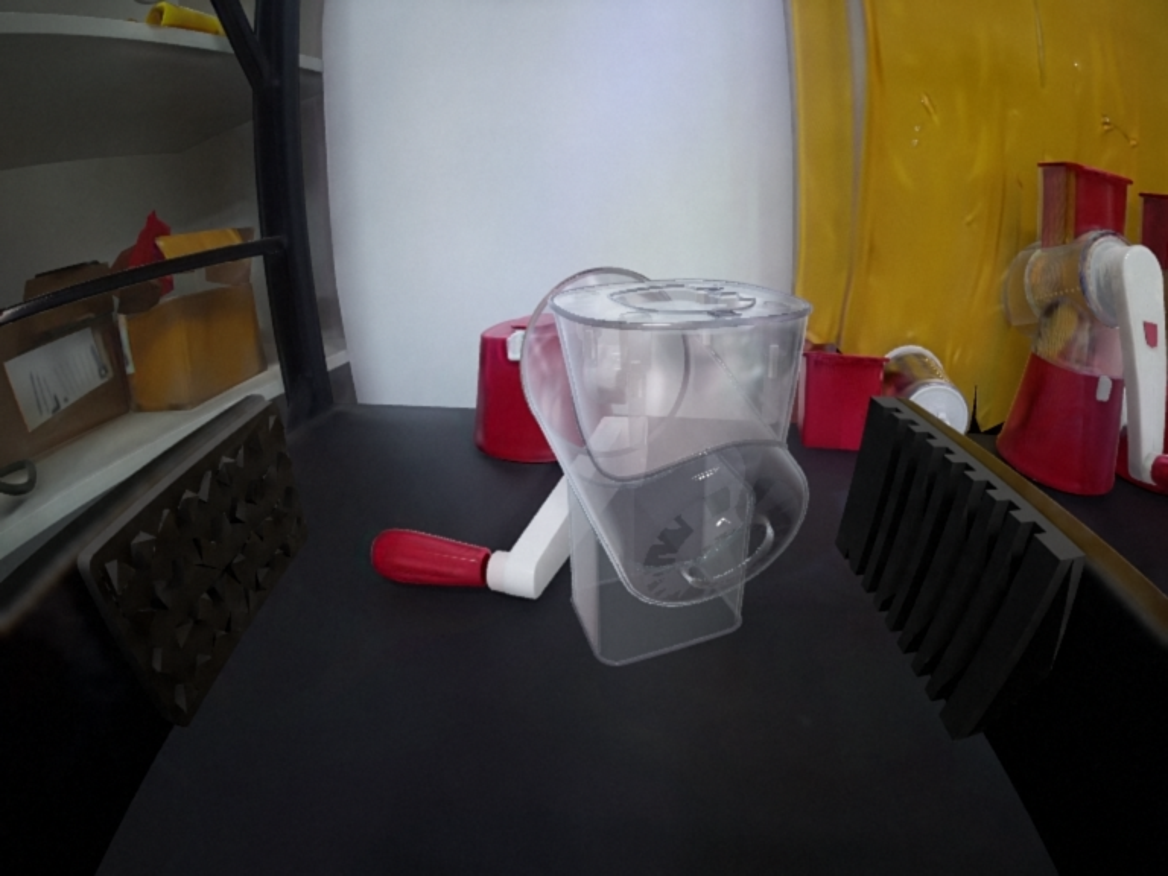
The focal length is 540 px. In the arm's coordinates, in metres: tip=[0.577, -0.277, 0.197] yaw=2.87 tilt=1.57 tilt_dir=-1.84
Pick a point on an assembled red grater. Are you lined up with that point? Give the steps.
Assembled red grater: pixel (1071, 300)
Going straight down, the gripper lands at: (605, 869)
Error right in the picture ≈ 0.337 m
Error up in the picture ≈ 0.208 m
Picture right, in the arm's axes = (cos(yaw), sin(yaw)) = (cos(2.87), sin(2.87)) = (-0.963, 0.268)
Picture up, in the arm's axes = (-sin(yaw), cos(yaw)) = (-0.268, -0.963)
Move = error right × picture right + error up × picture up = 0.337 × (-0.963, 0.268) + 0.208 × (-0.268, -0.963) = (-0.380, -0.110) m
Target = tip + move = (0.577, -0.277) + (-0.380, -0.110) = (0.197, -0.387) m
Length of the move = √((-0.380)² + (-0.110)²) = 0.396 m
Lined up (within 0.02 m)? 0.396 ≥ 0.02, so no
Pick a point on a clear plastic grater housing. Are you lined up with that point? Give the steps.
Clear plastic grater housing: pixel (682, 425)
Going straight down, the gripper lands at: (605, 869)
Error right in the picture ≈ 0.026 m
Error up in the picture ≈ 0.068 m
Picture right, in the arm's axes = (cos(yaw), sin(yaw)) = (cos(2.87), sin(2.87)) = (-0.963, 0.268)
Picture up, in the arm's axes = (-sin(yaw), cos(yaw)) = (-0.268, -0.963)
Move = error right × picture right + error up × picture up = 0.026 × (-0.963, 0.268) + 0.068 × (-0.268, -0.963) = (-0.043, -0.059) m
Target = tip + move = (0.577, -0.277) + (-0.043, -0.059) = (0.534, -0.336) m
Length of the move = √((-0.043)² + (-0.059)²) = 0.073 m
Lined up (within 0.02 m)? 0.073 ≥ 0.02, so no
